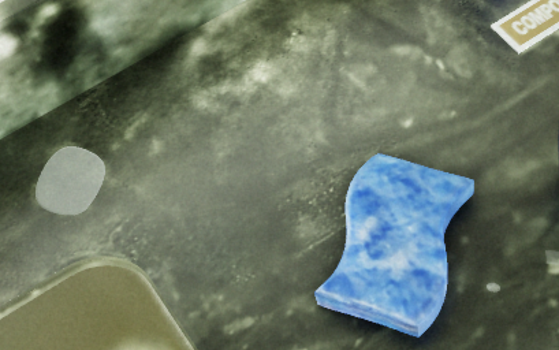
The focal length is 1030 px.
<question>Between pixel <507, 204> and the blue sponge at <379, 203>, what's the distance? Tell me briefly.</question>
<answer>Estimated: 3.4 inches.</answer>
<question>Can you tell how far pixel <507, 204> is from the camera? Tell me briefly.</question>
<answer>It's roughly 26.4 inches from the lens.</answer>
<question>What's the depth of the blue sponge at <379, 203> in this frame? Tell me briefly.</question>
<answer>That's 26.1 inches.</answer>
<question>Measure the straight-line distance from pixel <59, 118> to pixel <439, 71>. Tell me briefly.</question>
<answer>That's roughly 11.0 inches.</answer>
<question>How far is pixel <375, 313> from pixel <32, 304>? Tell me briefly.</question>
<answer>Close to 9.5 inches.</answer>
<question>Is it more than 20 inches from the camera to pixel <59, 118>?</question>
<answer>Yep.</answer>
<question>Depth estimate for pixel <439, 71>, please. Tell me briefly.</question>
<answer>Roughly 29.0 inches from the viewpoint.</answer>
